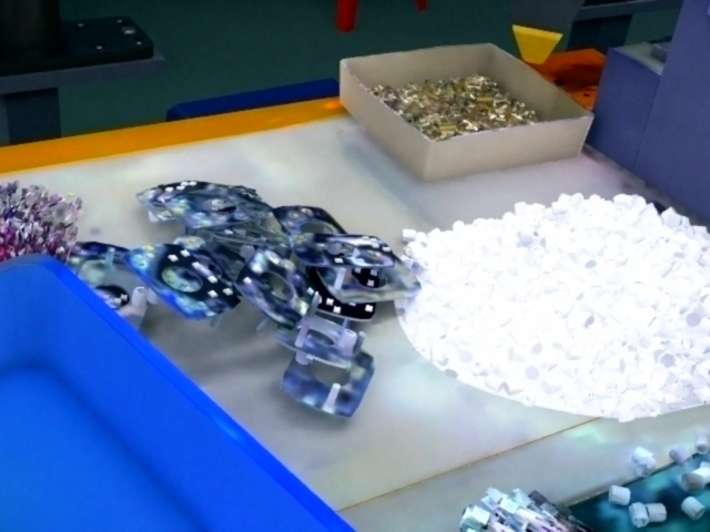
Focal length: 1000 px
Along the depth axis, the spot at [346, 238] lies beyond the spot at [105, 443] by 12.4 cm.
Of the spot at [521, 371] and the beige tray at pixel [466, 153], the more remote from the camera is the beige tray at pixel [466, 153].
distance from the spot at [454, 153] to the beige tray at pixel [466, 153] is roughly 1.2 cm
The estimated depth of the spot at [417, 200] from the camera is 70.2 cm.
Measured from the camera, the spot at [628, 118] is 75.1 cm away.
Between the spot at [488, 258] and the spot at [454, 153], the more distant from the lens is the spot at [454, 153].
